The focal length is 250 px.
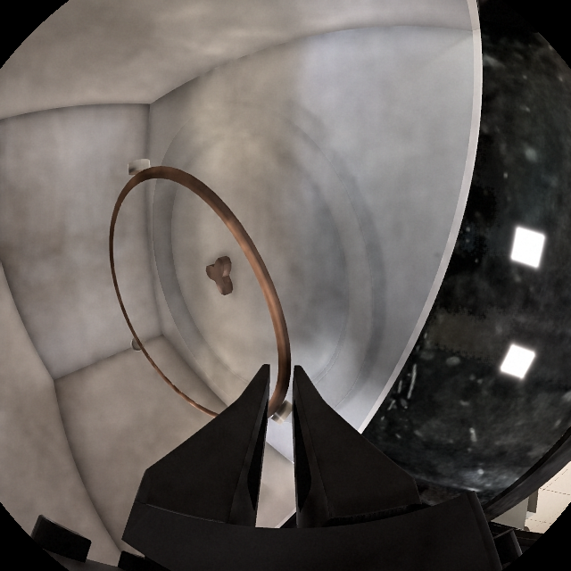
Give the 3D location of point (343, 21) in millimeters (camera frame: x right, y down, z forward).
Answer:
(23, -105, 56)

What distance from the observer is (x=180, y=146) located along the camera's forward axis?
0.17 metres

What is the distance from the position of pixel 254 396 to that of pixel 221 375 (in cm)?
18.6

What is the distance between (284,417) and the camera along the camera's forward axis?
0.359ft

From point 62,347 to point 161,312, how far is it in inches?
5.76

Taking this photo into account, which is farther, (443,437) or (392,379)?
(443,437)

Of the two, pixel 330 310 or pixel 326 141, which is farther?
pixel 330 310

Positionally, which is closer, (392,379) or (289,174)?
(392,379)

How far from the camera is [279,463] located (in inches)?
7.43

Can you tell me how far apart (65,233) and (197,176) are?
0.16m

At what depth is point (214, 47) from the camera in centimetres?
8.5

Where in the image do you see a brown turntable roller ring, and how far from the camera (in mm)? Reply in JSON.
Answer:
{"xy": [275, 408], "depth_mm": 116}

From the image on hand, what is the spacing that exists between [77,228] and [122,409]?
19.8cm

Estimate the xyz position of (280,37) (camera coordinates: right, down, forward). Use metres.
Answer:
(-0.002, -0.119, 0.075)

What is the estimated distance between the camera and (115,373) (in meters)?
0.24

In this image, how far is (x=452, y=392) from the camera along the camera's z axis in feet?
0.44

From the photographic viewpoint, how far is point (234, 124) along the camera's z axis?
13.3 cm

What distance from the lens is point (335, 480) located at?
37 millimetres
